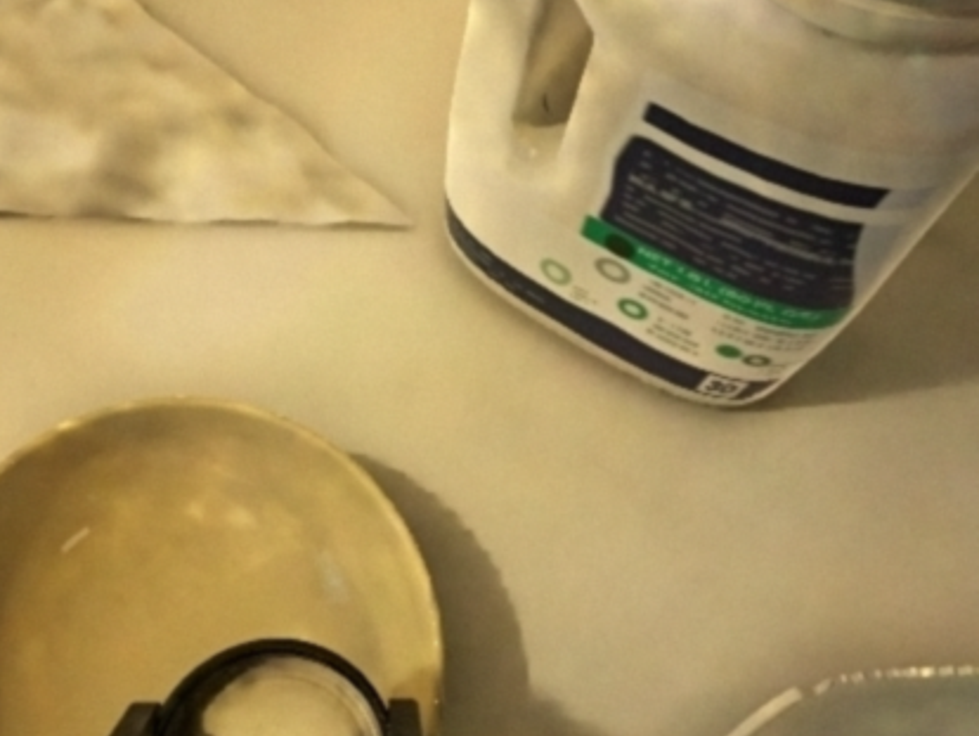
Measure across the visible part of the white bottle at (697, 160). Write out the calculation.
Actual size ≈ 12.0 cm
Edge pixels: (461, 54), (905, 253)
Size in pixels = √((905 - 461)² + (253 - 54)²) = 487 px
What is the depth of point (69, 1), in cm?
34.7
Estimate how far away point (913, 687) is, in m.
0.249
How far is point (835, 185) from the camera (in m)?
0.194
